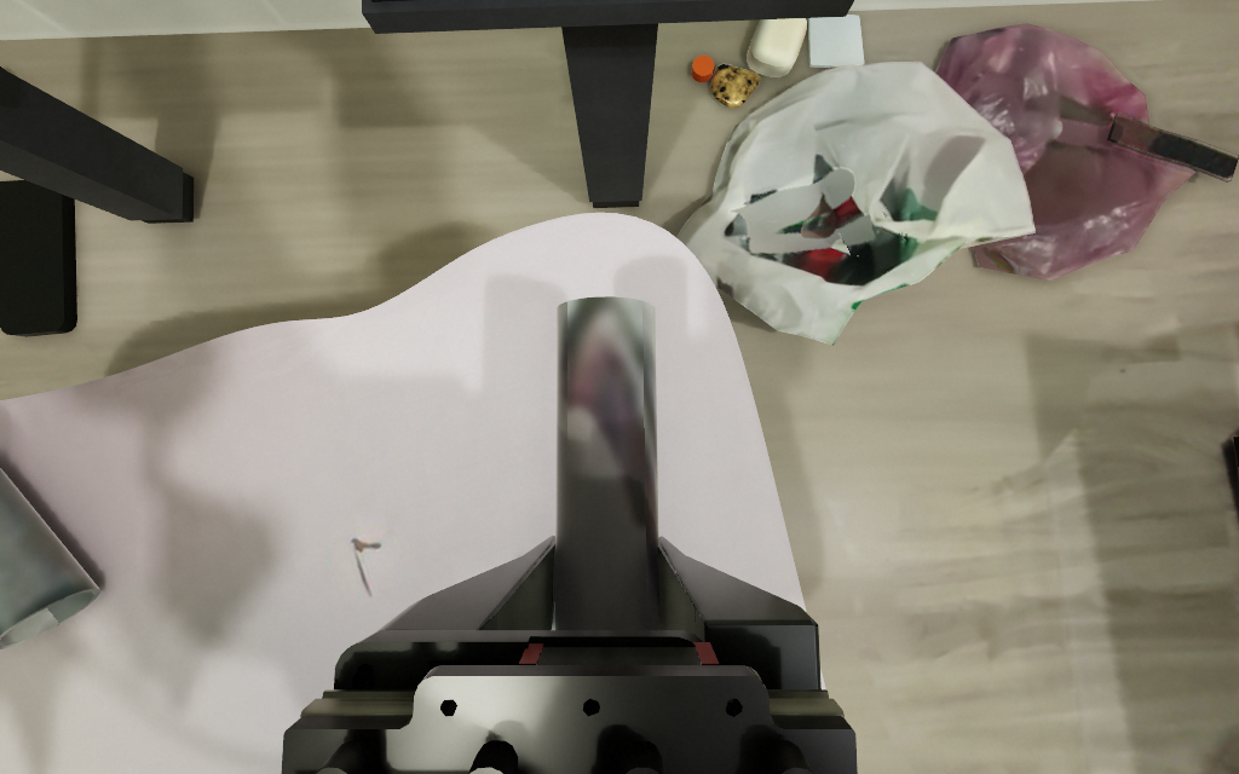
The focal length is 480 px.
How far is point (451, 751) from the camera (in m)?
0.067
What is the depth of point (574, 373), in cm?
14.5
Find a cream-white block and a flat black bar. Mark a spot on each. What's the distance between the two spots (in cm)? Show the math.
Cream-white block: at (788, 34), depth ≈ 48.4 cm
Flat black bar: at (1214, 163), depth ≈ 46.5 cm
Difference across the image ≈ 42.9 cm
Depth difference = 48.4 - 46.5 = 1.9 cm
Total distance = √(difference across the image² + depth difference²) = √(42.9² + 1.9²) = 42.9 cm
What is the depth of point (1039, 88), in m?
0.450
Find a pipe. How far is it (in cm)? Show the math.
Pixel: (594, 405)
Edges: (555, 463), (657, 463)
Size in pixels = 657 - 555 = 102 px
Real size ≈ 3.2 cm
Distance = focal length × real size / size in pixels = 480 × 3.2 / 102 = 15.1 cm
